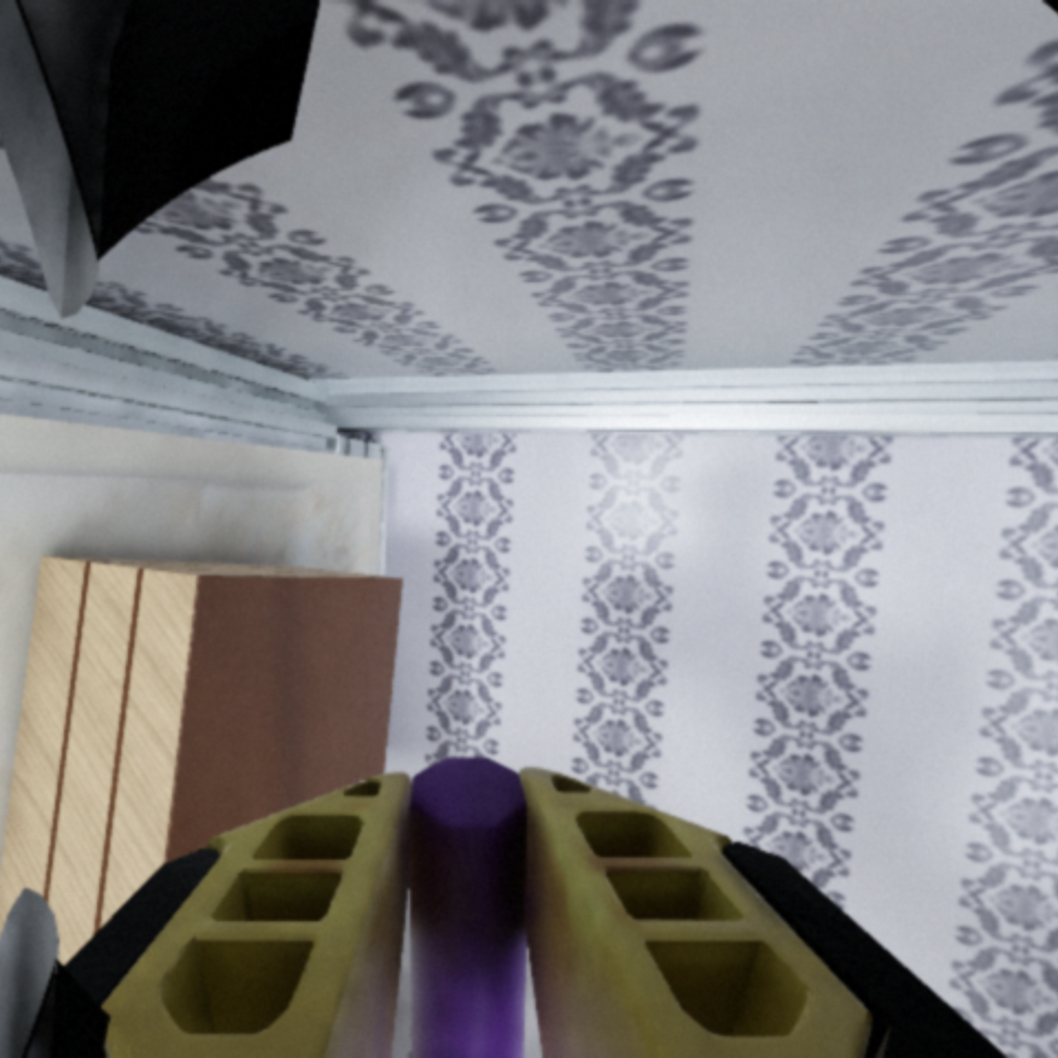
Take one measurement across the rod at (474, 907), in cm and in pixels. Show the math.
Physical size: about 1.7 cm
Edge pixels: (410, 907), (524, 907)
Size in the image = 524 - 410 = 114 px
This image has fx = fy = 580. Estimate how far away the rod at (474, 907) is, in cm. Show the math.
Distance = focal length * physical size / size in the image = 580 * 1.7 / 114 = 8.6 cm
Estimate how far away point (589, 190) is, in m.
0.182
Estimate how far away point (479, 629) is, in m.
0.520
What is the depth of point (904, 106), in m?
0.137
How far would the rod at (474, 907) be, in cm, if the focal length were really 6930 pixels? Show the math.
Distance = focal length * physical size / size in the image = 6930 * 1.7 / 114 = 103.3 cm
